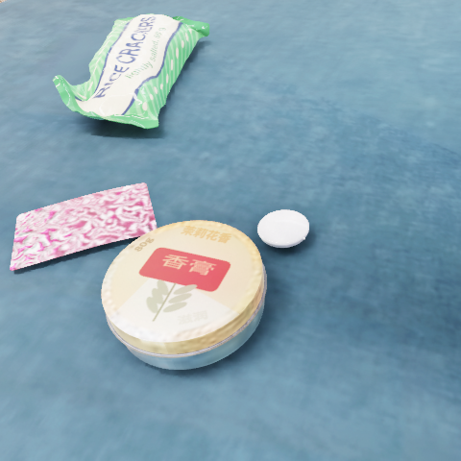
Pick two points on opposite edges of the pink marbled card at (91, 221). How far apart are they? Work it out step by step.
Physical size ~ 8.4 cm
Endpoints: (13, 242), (151, 205)
Apparent size = sqrt((151 - 13)**2 + (242 - 205)**2) = 143 px
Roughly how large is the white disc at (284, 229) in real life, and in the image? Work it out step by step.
Physical size ~ 2.9 cm
Endpoints: (257, 229), (309, 229)
Apparent size = 309 - 257 = 52 px
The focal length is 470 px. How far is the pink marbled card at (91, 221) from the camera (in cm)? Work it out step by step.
Depth = focal length * physical size / apparent size = 470 * 8.4 / 143 = 27.6 cm
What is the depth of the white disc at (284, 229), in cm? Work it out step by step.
Depth = focal length * physical size / apparent size = 470 * 2.9 / 52 = 26.2 cm
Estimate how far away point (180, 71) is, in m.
0.44
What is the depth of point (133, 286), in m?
0.22
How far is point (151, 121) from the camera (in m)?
0.36
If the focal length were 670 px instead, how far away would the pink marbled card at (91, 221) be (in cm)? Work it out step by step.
Depth = focal length * physical size / apparent size = 670 * 8.4 / 143 = 39.4 cm
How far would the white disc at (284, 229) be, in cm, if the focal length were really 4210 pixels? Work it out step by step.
Depth = focal length * physical size / apparent size = 4210 * 2.9 / 52 = 234.8 cm
